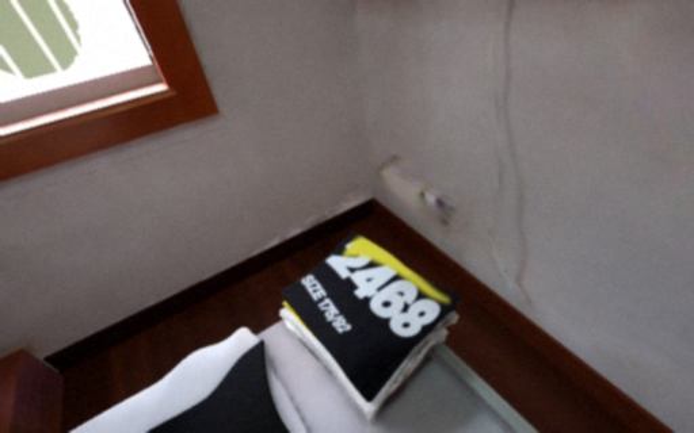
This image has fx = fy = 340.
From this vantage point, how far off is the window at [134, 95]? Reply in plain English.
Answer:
In camera coordinates, the window at [134, 95] has a depth of 0.940 m.
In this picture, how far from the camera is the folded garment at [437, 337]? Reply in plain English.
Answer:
The folded garment at [437, 337] is at a depth of 0.371 m.
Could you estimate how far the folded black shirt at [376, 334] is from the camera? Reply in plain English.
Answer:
The folded black shirt at [376, 334] appears at a camera distance of 0.354 m.
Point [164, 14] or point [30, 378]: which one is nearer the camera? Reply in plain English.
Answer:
Between point [164, 14] and point [30, 378], the one closer to the camera is point [164, 14].
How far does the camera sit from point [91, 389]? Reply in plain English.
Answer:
Judging by eye, point [91, 389] is 1.181 m from the camera.
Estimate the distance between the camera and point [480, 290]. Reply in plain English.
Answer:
The camera sees point [480, 290] at a depth of 1.221 m.
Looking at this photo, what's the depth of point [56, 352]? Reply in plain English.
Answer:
Judging by eye, point [56, 352] is 1.197 m from the camera.
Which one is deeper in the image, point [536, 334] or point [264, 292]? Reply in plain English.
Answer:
Given point [264, 292] and point [536, 334], the farther one from the lens is point [264, 292].
